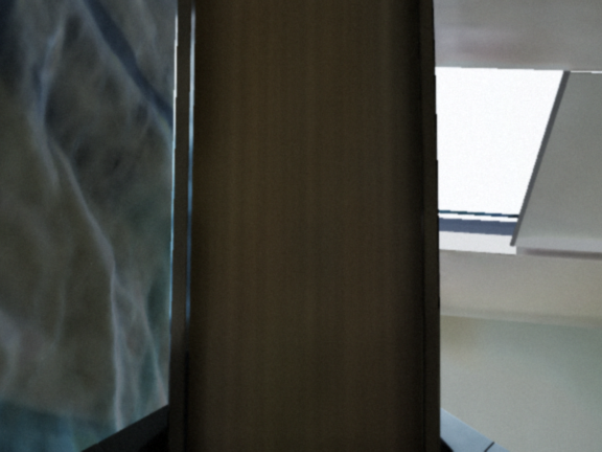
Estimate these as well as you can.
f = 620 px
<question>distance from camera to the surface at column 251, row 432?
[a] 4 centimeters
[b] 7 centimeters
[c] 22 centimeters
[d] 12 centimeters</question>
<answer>[d]</answer>
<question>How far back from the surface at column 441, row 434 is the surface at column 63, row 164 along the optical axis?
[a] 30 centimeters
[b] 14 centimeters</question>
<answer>[b]</answer>
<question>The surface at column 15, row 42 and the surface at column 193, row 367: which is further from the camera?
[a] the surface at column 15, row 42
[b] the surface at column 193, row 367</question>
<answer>[a]</answer>
